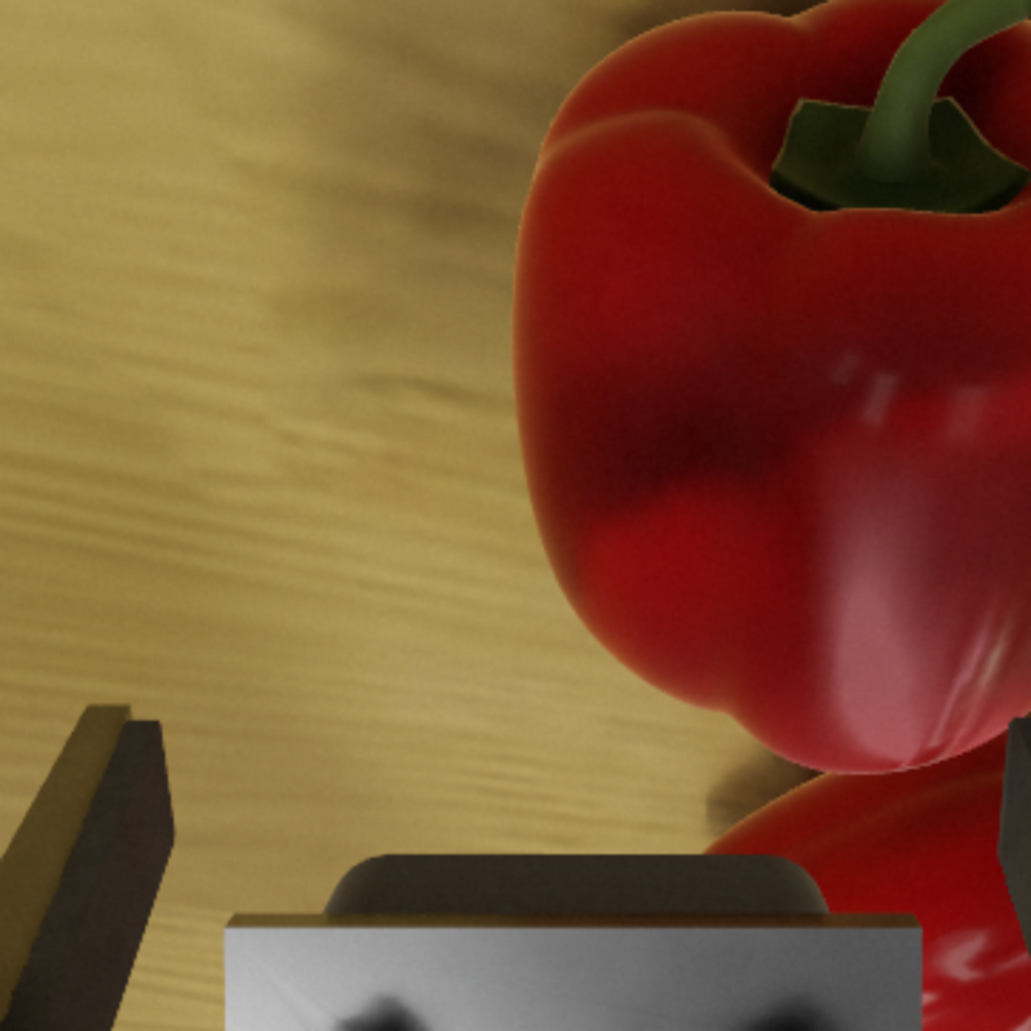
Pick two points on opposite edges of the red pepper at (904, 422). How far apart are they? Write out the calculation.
Physical span ≈ 8.5 cm
Edge pixels: (833, 0), (960, 754)
Span in the image = √((960 − 833)² + (754 − 0)²) = 765 px
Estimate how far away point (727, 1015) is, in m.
0.069
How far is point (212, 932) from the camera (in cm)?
35.1
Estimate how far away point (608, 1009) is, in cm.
6.9
